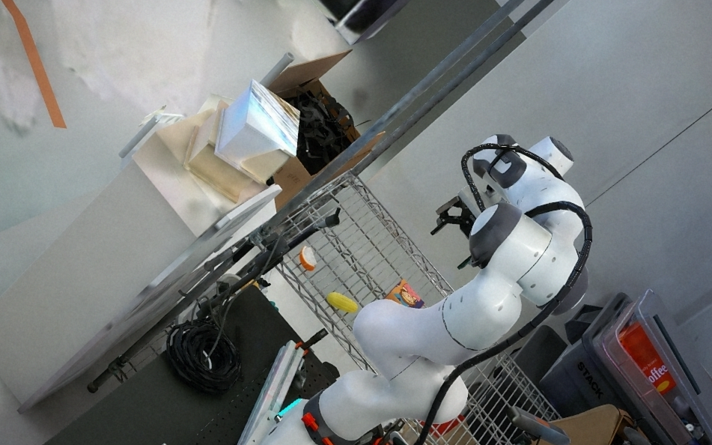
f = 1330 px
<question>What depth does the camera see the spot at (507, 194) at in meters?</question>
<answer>2.39 metres.</answer>
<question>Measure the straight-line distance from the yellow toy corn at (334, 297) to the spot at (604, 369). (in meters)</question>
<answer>0.89 metres.</answer>
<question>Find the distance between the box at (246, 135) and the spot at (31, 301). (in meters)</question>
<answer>0.79 metres.</answer>
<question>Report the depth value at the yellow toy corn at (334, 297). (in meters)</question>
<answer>3.09 metres.</answer>
